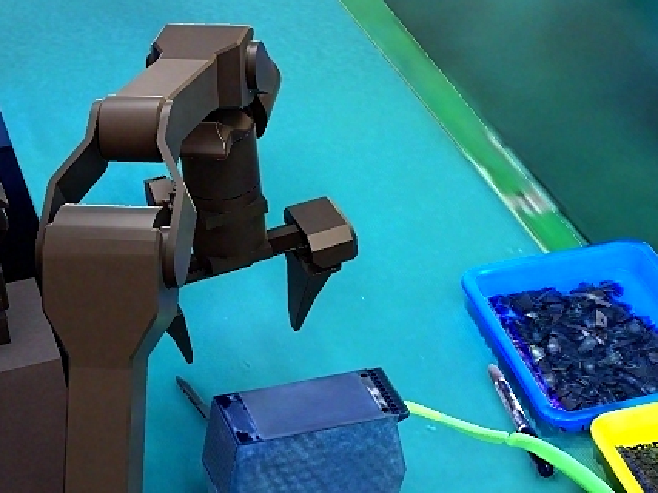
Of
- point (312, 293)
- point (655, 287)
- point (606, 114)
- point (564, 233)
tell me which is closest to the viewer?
point (312, 293)

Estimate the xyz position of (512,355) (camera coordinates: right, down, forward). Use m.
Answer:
(0.152, 0.090, 1.402)

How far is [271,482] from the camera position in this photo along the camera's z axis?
120.4 cm

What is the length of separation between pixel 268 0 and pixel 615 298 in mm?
777

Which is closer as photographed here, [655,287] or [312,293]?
[312,293]

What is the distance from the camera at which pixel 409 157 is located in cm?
174.8

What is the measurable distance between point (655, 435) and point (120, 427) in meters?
0.54

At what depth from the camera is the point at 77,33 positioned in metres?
2.06

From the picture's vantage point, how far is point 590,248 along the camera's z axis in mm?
1531

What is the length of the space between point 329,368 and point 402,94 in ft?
1.67

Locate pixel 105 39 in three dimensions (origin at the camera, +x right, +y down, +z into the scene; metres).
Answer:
(-0.270, -0.251, 2.040)

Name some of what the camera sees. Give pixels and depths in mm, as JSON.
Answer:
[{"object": "pen", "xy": [504, 389], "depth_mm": 1391}, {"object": "thin dark strip", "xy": [207, 409], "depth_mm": 1401}, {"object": "flat green cable", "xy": [578, 469], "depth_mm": 1275}]

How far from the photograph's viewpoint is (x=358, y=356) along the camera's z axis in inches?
57.47

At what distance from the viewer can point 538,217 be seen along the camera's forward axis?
163.5 centimetres

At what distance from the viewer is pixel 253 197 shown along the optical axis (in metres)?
1.23

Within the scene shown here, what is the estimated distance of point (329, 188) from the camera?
1.71 meters

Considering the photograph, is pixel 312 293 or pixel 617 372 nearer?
pixel 312 293

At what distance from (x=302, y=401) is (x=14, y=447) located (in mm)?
404
